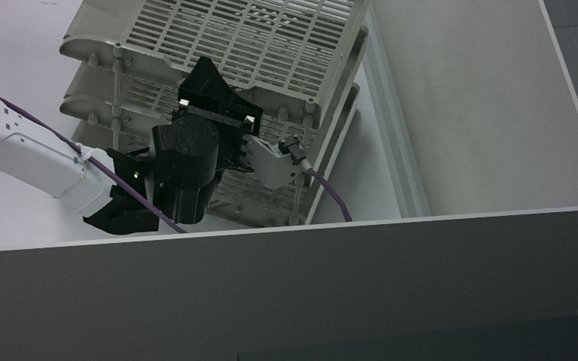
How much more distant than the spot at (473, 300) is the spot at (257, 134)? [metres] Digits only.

0.32

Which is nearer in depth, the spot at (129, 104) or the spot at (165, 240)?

spot at (165, 240)

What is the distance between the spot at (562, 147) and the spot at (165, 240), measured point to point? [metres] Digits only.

0.44

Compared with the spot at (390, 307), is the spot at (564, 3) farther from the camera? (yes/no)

Yes.

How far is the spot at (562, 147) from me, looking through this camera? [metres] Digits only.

2.07

